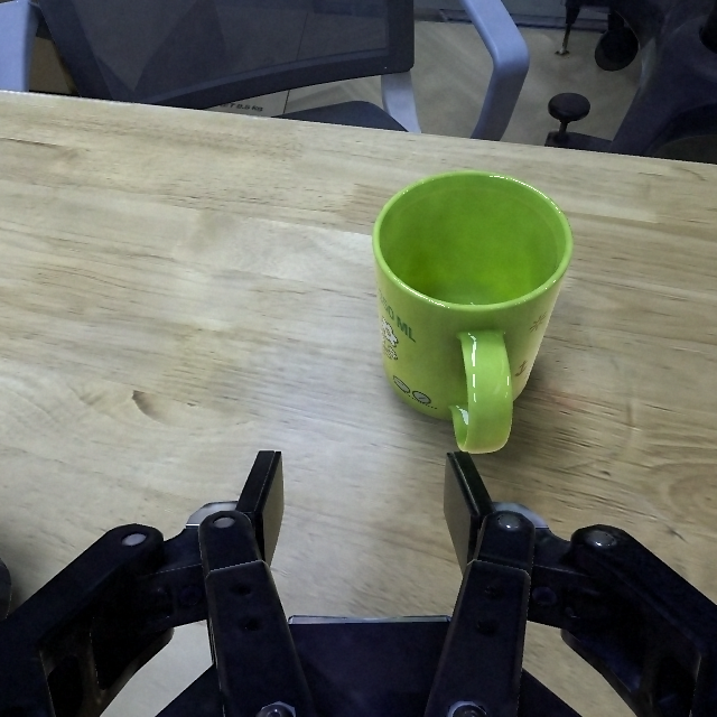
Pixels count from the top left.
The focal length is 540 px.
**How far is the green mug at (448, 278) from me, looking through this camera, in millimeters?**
310 millimeters

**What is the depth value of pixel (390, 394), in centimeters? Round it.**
30 centimeters

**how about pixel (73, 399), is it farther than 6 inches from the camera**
Yes

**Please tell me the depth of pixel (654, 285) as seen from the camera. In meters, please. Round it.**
0.33 meters

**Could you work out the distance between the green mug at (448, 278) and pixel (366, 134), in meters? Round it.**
0.19 meters

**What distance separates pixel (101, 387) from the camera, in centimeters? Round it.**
32 centimeters

